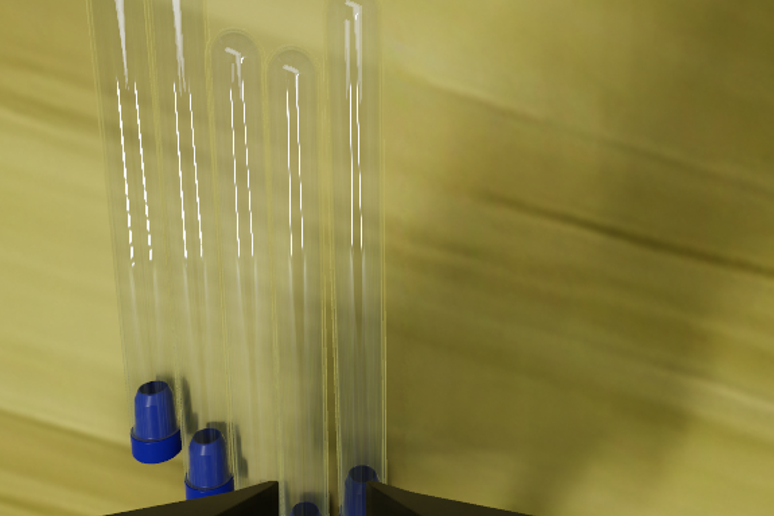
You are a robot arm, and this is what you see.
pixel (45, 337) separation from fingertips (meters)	0.10
